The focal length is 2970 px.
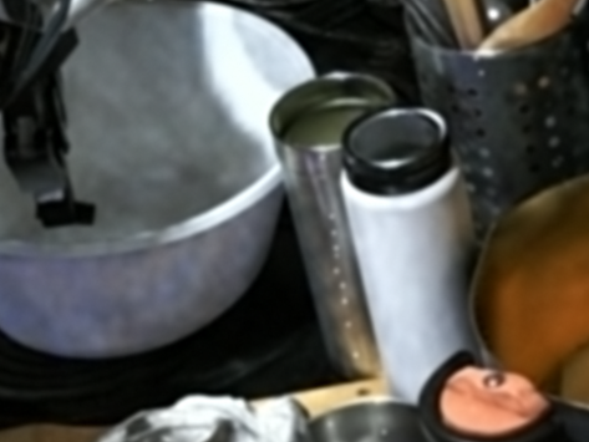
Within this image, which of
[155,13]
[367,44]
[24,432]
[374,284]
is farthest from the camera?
[367,44]

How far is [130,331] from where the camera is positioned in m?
1.891

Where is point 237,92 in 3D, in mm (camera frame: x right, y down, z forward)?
(-39, -87, 2014)

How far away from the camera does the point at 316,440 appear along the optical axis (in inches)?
71.39

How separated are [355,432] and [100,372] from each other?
0.642 ft

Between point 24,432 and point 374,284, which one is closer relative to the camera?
point 374,284

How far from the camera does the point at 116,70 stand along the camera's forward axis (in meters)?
2.044

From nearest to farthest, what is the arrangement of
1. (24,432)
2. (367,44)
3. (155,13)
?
(24,432)
(155,13)
(367,44)

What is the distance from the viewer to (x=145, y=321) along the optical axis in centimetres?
188.6

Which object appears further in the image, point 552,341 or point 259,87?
point 259,87

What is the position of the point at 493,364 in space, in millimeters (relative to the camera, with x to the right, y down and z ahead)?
(112, 80, 1666)

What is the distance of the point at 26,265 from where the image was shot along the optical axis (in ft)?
6.032

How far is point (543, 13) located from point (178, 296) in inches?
11.48

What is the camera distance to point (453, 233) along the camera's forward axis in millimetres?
1732

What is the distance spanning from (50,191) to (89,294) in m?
0.074

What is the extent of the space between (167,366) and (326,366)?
0.105 metres

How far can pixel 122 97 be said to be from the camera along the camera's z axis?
6.729 ft

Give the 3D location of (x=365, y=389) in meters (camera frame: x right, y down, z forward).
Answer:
(0.045, 0.106, 1.873)

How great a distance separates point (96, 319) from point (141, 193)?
8.11 inches

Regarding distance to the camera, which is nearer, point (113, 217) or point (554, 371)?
point (554, 371)

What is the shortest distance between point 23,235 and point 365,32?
0.334m

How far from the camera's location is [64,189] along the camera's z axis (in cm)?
191.1

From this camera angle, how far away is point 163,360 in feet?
6.529
